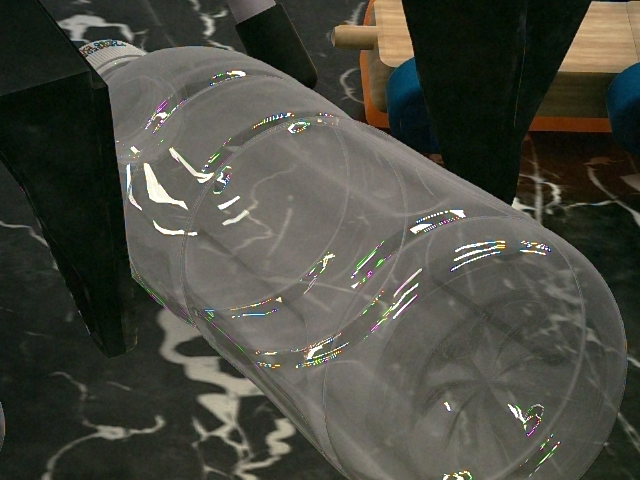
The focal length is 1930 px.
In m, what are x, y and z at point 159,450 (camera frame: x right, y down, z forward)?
(-0.036, 0.047, 0.429)

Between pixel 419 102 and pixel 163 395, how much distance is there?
13.4 centimetres

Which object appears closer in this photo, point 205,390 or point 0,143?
point 0,143

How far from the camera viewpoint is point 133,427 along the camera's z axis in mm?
436

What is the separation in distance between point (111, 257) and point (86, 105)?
0.039m

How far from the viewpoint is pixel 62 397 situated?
445 mm

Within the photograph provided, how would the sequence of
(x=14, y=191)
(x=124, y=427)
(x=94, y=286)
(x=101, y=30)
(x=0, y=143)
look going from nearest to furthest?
(x=0, y=143) < (x=94, y=286) < (x=124, y=427) < (x=14, y=191) < (x=101, y=30)

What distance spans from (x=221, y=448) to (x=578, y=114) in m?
0.185

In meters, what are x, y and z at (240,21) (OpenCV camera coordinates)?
(-0.024, -0.066, 0.586)

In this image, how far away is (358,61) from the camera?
62.9cm

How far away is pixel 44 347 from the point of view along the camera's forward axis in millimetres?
463

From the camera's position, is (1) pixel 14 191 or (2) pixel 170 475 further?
(1) pixel 14 191

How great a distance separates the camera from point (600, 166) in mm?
571

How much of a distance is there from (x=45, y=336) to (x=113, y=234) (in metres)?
0.081

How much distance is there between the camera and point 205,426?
438mm

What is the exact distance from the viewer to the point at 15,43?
374 millimetres

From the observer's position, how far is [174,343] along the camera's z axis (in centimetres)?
46.9

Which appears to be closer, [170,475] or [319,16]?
[170,475]

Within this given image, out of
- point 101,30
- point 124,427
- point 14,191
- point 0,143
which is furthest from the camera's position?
point 101,30

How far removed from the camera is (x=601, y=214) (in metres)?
0.544

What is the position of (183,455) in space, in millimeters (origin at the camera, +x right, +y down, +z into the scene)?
(-30, 48, 428)

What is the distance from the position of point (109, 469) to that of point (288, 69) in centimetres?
19.4

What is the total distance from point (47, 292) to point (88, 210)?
104mm
